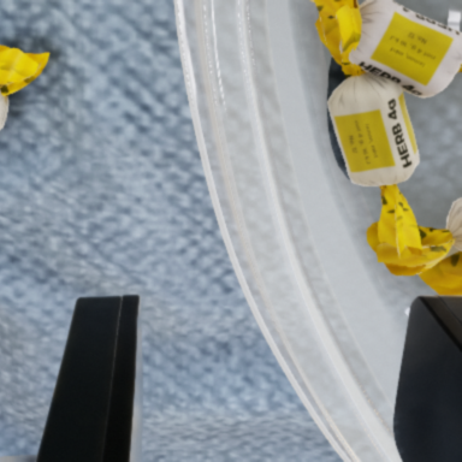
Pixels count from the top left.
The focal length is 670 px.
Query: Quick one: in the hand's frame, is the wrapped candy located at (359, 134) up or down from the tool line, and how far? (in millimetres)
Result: 12 millimetres up
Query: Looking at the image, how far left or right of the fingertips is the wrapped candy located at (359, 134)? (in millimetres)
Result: 31 millimetres to the right
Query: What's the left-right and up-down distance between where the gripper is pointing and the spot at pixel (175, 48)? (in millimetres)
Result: 9 millimetres to the left, 29 millimetres up
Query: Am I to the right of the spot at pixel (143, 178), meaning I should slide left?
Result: Yep
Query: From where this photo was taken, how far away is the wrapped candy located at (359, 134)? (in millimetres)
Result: 147 millimetres
